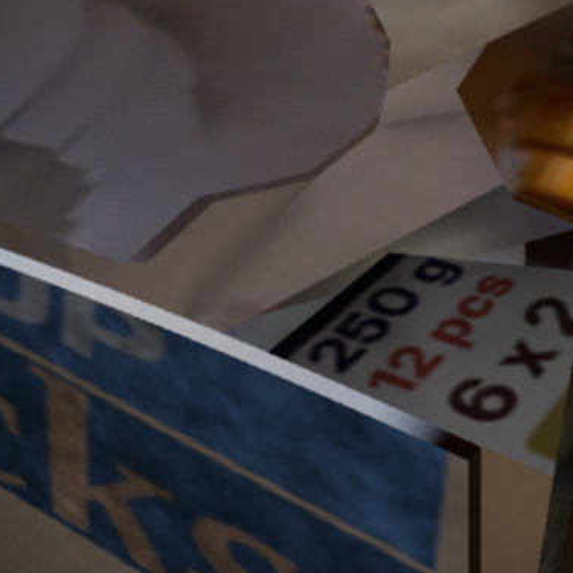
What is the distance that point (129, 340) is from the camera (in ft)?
0.791

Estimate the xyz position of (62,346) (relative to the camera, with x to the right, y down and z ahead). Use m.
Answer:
(-0.043, 0.012, 0.254)

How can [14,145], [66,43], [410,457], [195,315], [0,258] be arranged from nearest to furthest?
[410,457] < [0,258] < [14,145] < [66,43] < [195,315]

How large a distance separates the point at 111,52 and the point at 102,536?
123mm

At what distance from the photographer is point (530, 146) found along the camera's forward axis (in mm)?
378

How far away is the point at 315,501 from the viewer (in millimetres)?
242

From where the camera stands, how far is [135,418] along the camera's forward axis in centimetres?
25.6

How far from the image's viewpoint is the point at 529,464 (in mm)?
301

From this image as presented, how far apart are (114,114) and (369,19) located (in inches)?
2.69

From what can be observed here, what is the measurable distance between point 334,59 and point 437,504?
140 millimetres

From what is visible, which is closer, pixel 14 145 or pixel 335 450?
pixel 335 450

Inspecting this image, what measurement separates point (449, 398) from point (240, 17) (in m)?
0.110

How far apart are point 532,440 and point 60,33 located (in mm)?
159

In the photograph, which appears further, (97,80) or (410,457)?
(97,80)

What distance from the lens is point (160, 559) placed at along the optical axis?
286mm

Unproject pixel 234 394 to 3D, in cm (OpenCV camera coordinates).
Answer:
(-0.9, 1.9, 23.5)

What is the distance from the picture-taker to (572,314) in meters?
0.340

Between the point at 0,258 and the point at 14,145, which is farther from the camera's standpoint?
the point at 14,145

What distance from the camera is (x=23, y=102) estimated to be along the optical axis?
1.086 ft

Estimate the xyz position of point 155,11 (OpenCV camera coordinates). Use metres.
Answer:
(-0.033, -0.070, 0.341)

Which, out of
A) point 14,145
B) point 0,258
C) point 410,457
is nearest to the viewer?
point 410,457

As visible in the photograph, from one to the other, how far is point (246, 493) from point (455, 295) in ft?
0.387

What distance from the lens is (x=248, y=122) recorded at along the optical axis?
320mm
